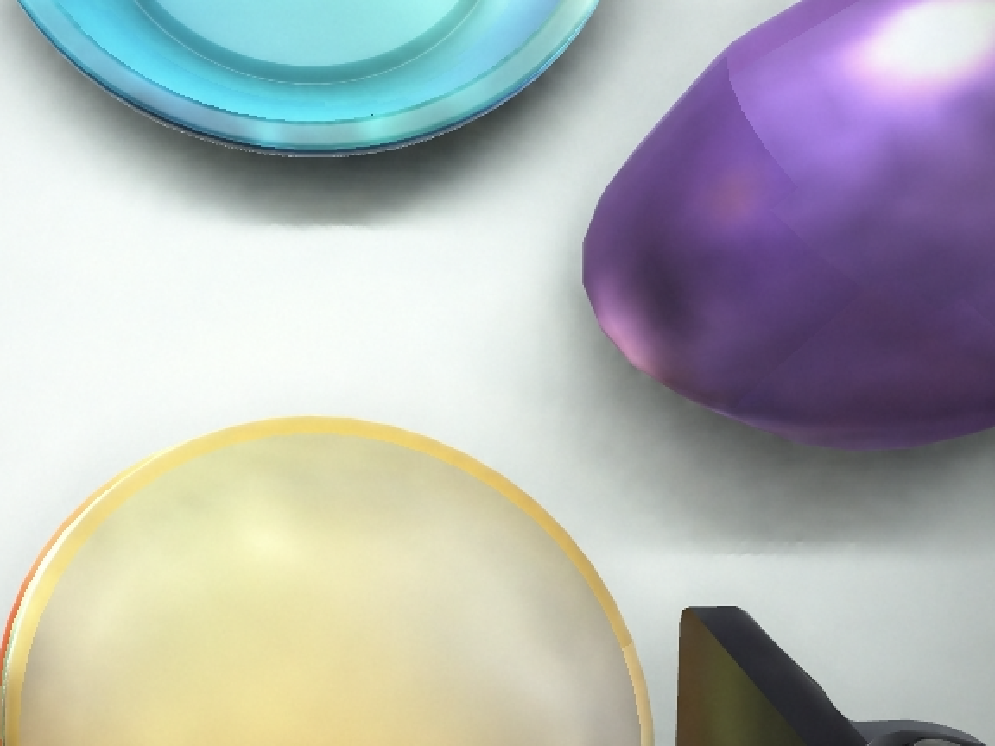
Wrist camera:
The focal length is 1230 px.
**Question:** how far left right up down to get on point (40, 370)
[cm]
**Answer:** left 4.2 cm, then up 3.0 cm

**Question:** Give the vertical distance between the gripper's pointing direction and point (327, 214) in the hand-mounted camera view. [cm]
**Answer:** up 5.3 cm

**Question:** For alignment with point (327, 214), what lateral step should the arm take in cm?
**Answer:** right 0.2 cm

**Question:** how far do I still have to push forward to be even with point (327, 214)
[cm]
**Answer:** 4.6 cm

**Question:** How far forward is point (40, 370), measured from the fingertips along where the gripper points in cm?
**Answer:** 3.8 cm

